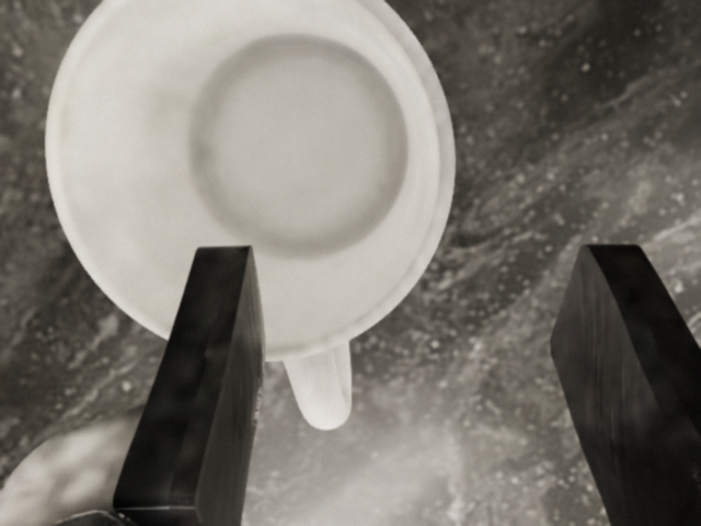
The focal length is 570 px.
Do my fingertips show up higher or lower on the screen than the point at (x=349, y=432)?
higher
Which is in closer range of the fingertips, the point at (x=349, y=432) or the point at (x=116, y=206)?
the point at (x=116, y=206)
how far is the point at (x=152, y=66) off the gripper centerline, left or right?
5.6cm left
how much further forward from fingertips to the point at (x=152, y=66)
7.0cm
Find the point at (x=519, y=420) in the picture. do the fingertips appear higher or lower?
higher
